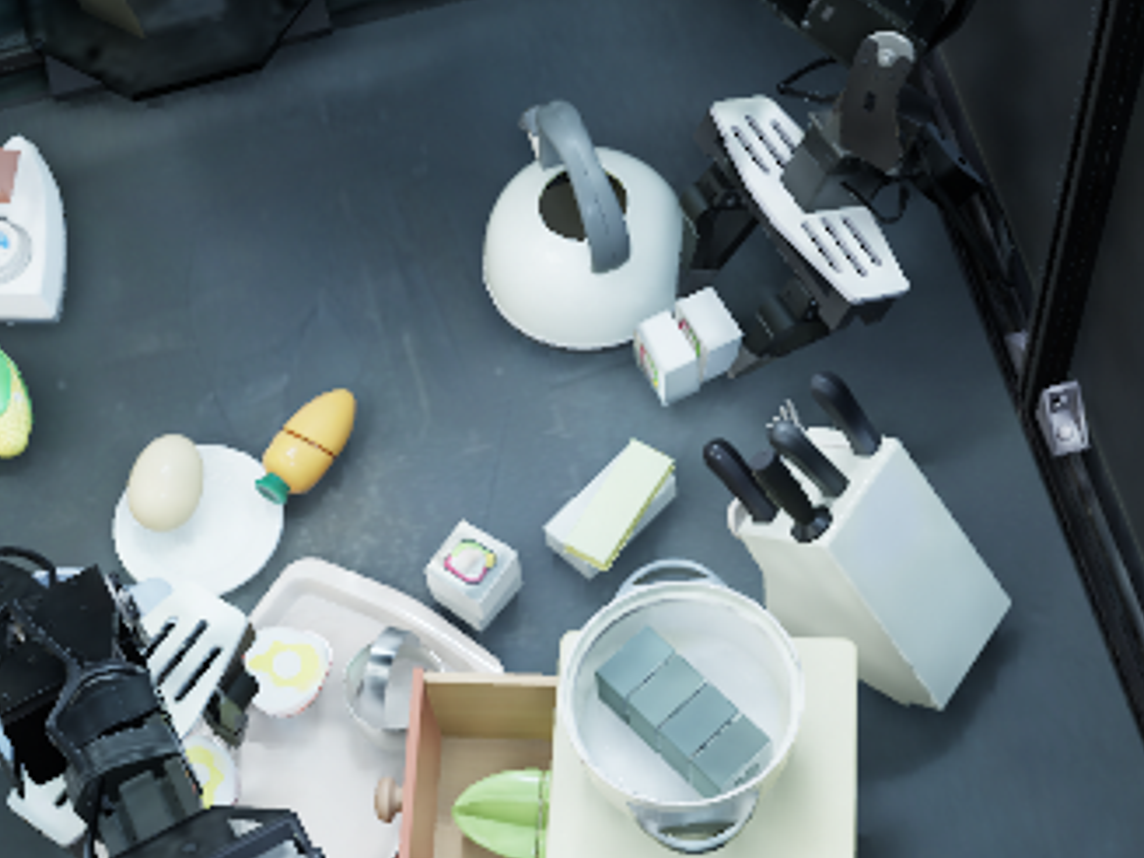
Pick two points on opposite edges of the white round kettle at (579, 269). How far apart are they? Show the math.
Physical size ≈ 12.1 cm
Edges: (556, 349), (616, 150)
Apparent size = √((616 − 556)² + (349 − 150)²) = 208 px
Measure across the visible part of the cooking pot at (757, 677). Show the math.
Physical size ≈ 11.9 cm
Edges: (605, 797), (766, 609)
Apparent size = √((766 − 605)² + (797 − 609)²) = 248 px
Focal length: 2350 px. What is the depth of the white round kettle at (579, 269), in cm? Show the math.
Distance from the camera = focal length × physical size / apparent size = 2350 × 12.1 / 208 = 136.7 cm
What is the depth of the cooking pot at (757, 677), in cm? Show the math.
Distance from the camera = focal length × physical size / apparent size = 2350 × 11.9 / 248 = 112.8 cm
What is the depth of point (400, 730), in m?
1.28
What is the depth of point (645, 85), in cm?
147.3
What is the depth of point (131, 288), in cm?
145.5
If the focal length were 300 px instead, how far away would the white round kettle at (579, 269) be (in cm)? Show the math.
Distance from the camera = focal length × physical size / apparent size = 300 × 12.1 / 208 = 17.5 cm
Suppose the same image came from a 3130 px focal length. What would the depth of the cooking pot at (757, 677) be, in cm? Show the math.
Distance from the camera = focal length × physical size / apparent size = 3130 × 11.9 / 248 = 150.2 cm
